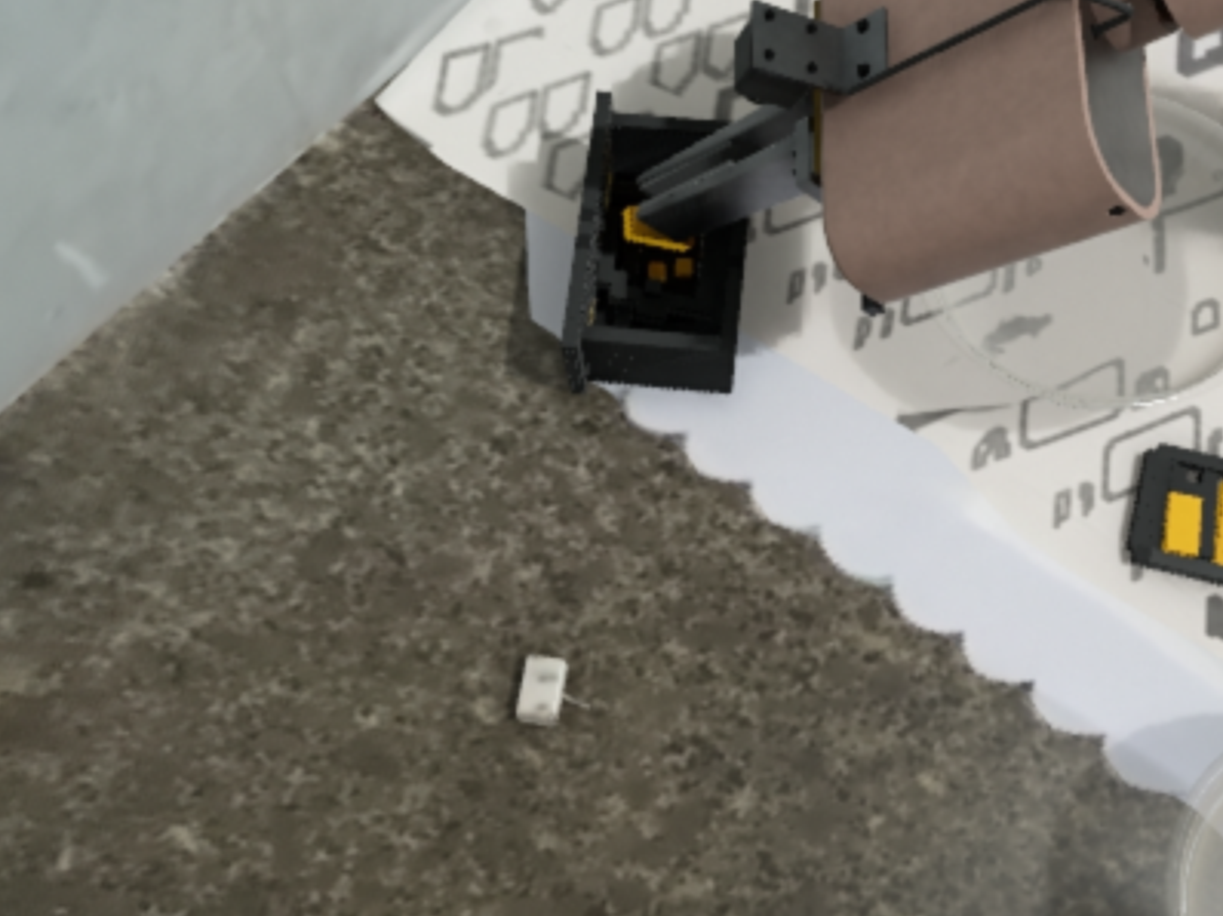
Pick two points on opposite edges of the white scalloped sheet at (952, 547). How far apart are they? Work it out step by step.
Physical size ≈ 6.3 cm
Endpoints: (903, 617), (986, 501)
Apparent size = √((986 − 903)² + (617 − 501)²) = 143 px
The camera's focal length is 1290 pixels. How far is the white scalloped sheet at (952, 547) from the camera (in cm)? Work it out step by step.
Distance = focal length × physical size / apparent size = 1290 × 6.3 / 143 = 56.8 cm
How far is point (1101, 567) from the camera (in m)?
0.541
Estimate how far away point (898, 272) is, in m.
0.426
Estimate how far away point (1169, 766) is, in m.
0.515
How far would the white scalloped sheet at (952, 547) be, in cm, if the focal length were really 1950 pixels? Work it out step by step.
Distance = focal length × physical size / apparent size = 1950 × 6.3 / 143 = 85.9 cm
